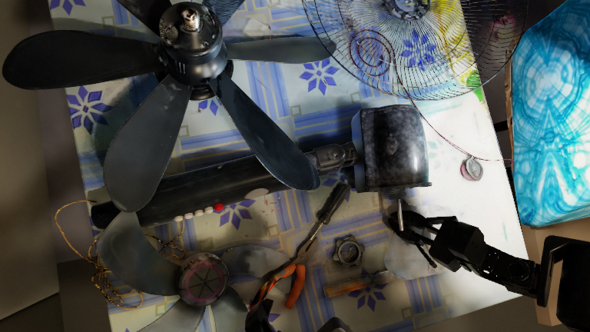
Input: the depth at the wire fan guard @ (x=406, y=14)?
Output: 74.9 cm
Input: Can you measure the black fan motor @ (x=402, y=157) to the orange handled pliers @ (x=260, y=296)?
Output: 37.5 cm
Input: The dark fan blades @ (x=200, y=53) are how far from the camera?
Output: 53.1 cm
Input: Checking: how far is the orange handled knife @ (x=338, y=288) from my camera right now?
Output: 68.7 cm
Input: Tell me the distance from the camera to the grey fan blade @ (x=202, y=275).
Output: 62.5 cm
